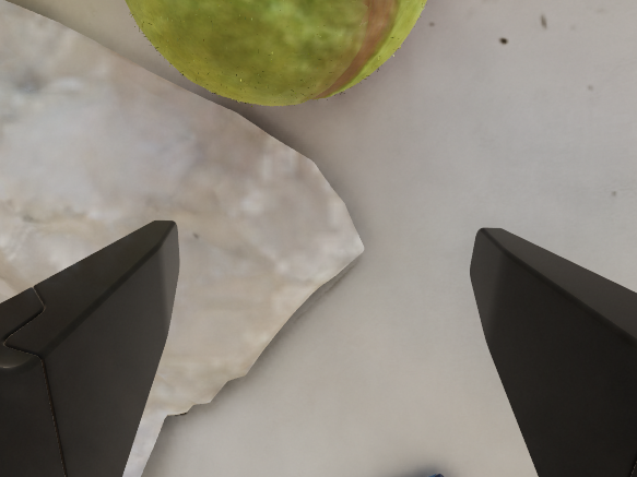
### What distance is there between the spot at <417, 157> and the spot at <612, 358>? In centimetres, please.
About 10.8 cm

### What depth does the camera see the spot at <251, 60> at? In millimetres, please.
About 102 mm

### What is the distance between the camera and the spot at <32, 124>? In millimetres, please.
About 178 mm

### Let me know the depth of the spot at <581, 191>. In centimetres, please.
About 16.9 cm

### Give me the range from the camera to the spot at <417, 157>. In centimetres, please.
About 17.4 cm

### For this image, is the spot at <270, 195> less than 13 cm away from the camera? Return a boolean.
False

